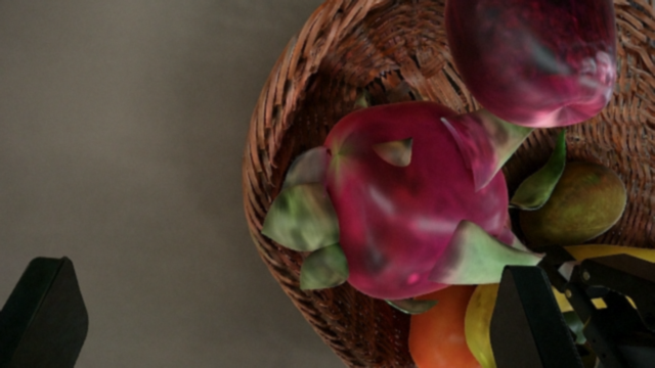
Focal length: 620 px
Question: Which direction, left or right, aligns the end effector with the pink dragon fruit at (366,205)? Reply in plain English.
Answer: Right!

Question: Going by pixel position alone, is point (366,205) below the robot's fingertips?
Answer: No.

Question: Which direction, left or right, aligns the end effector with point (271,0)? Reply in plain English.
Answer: Left!

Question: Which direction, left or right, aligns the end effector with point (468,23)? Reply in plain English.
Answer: Right!

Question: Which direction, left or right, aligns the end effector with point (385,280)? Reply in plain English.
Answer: Right!

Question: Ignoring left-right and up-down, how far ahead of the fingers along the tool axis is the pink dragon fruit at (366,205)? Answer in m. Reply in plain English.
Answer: About 0.113 meters, forward only.

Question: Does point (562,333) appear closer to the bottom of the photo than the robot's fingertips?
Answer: Yes.

